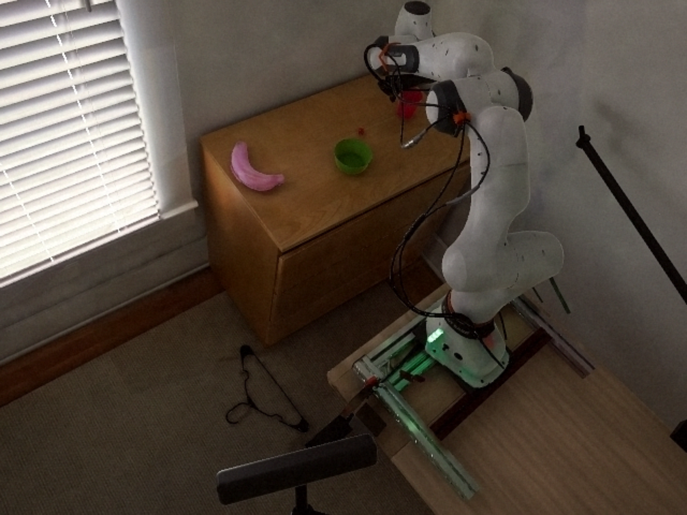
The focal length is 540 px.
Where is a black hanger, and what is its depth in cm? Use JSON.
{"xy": [303, 422], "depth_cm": 200.5}
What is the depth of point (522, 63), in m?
1.585
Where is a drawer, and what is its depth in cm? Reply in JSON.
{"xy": [296, 298], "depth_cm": 184.4}
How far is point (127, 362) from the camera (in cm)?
203.0
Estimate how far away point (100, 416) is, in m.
1.910
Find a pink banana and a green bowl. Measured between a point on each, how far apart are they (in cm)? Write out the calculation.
Pink banana: pixel (268, 181), depth ≈ 154.8 cm
Green bowl: pixel (355, 160), depth ≈ 170.0 cm
Gap across the image ≈ 26.9 cm
Depth gap = 170.0 - 154.8 = 15.2 cm
Distance = √(gap across the image² + depth gap²) = √(26.9² + 15.2²) = 30.9 cm
